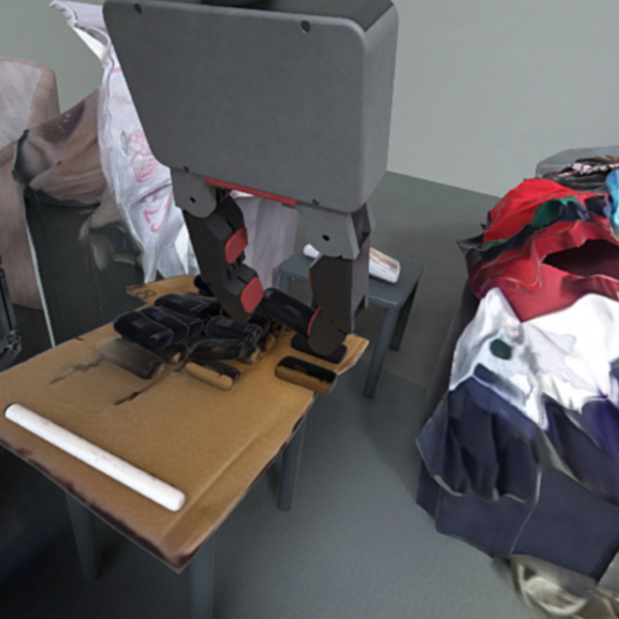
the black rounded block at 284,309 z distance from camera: 47.8 cm
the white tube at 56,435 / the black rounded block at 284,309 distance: 26.0 cm
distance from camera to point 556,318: 68.6 cm
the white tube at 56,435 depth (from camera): 44.5 cm
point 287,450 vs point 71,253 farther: Point 71,253
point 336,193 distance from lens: 29.5 cm
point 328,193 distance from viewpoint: 29.8 cm
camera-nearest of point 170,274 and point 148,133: Point 148,133
